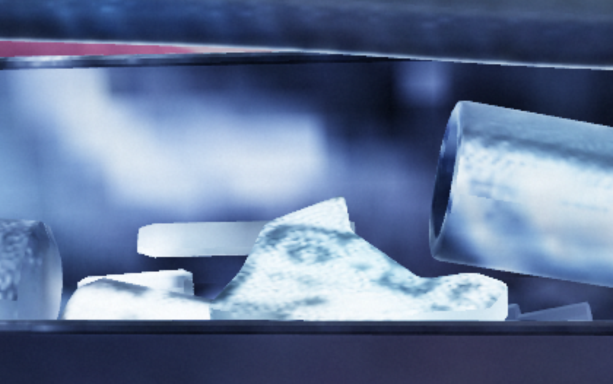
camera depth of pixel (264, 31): 46.4 centimetres
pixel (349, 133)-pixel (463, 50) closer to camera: pixel (463, 50)
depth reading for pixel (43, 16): 46.8 centimetres
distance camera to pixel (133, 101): 53.6 centimetres
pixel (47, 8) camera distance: 46.7 centimetres
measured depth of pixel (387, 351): 46.4 centimetres
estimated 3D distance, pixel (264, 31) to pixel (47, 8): 3.7 centimetres
